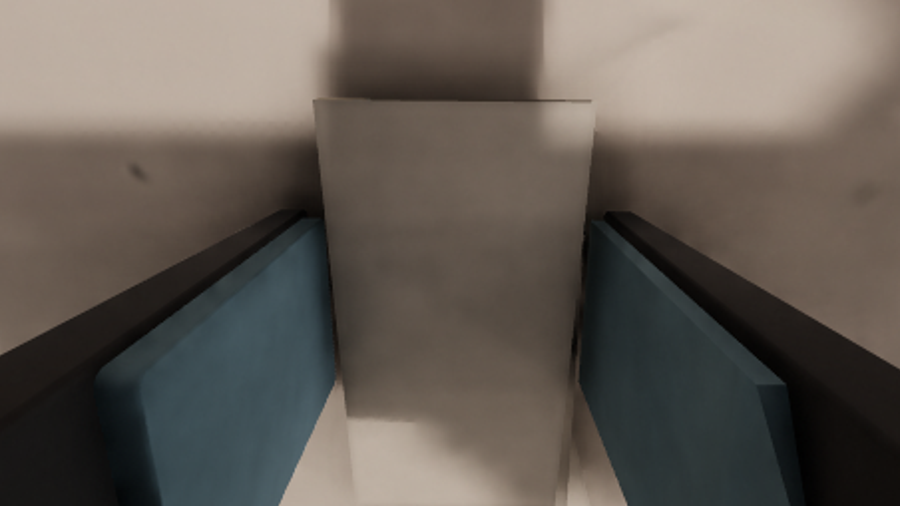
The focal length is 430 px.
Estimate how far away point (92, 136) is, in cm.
6.1
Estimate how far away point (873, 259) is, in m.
0.069
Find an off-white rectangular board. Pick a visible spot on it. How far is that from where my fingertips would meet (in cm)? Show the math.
Where the fingertips would meet: at (455, 304), depth ~ 6.8 cm
Off-white rectangular board: at (439, 281), depth ~ 6.2 cm
Forward = object depth - fingertip depth = 6.2 - 6.8 = -0.6 cm
Right of the fingertips ~ -0.2 cm
Down from the fingertips ~ -0.5 cm
Distance = sqrt(forward**2 + right**2 + down**2) = sqrt((-0.6)**2 + (-0.2)**2 + (-0.5)**2) = 0.8 cm
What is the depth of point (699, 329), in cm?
3.5
